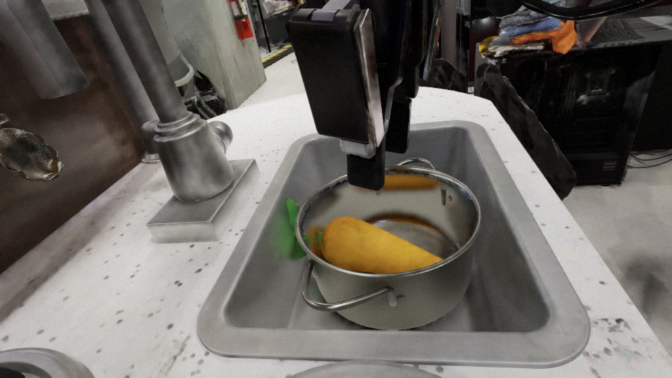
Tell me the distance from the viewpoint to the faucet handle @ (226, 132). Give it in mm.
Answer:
293
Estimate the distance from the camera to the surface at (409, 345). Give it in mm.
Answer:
151
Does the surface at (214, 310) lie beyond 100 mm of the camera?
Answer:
yep
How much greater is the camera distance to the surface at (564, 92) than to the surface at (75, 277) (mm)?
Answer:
780
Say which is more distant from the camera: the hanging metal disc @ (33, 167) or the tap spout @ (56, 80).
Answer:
hanging metal disc
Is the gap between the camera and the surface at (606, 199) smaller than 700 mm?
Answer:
nope
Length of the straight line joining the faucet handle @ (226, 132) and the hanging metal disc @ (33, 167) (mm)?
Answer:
128
